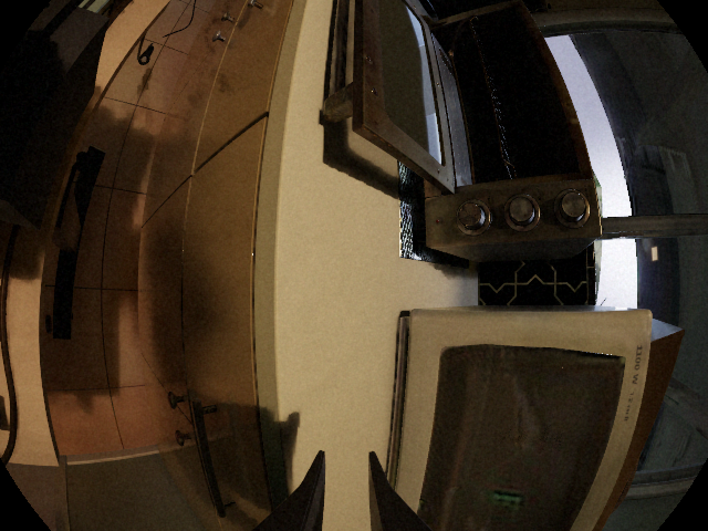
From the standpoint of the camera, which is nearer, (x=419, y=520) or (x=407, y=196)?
(x=419, y=520)

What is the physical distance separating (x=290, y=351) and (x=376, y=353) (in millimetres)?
127

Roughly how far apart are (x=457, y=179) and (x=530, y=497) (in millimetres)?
410

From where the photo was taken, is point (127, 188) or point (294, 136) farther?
point (127, 188)

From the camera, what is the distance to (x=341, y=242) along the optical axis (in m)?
0.266

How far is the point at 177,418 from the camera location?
1.348 ft

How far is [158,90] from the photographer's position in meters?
0.791

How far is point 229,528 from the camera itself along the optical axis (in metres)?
0.300

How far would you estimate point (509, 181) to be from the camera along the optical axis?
291 millimetres

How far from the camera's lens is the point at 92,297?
643 millimetres

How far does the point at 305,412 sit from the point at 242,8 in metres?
0.782

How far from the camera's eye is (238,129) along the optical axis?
277 millimetres

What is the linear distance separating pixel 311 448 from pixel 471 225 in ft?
0.943

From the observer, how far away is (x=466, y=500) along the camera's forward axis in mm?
229

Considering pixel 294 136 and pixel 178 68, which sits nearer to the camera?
pixel 294 136

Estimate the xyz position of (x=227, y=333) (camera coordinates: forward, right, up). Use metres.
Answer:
(0.255, -0.128, -0.069)

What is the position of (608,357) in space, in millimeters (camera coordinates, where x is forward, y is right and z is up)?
(175, 243, -88)

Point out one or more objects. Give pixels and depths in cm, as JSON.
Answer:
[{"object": "toaster oven", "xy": [456, 93], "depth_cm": 44.3}]
